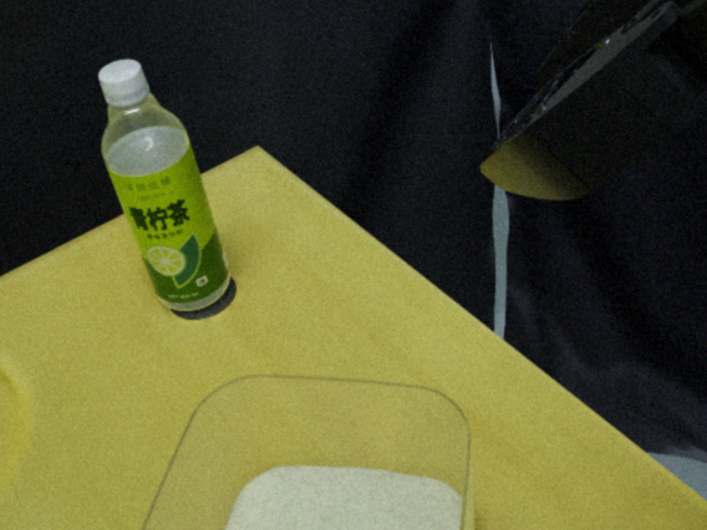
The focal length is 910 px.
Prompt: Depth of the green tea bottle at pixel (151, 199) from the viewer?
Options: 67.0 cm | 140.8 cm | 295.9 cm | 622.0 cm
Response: 67.0 cm

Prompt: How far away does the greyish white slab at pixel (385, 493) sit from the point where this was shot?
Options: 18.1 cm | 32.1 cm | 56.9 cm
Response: 56.9 cm

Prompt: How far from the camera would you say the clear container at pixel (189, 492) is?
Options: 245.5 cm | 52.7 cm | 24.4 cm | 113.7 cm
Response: 52.7 cm

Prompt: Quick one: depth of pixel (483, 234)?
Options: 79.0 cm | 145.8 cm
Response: 145.8 cm

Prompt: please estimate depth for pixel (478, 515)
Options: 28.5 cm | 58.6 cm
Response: 58.6 cm

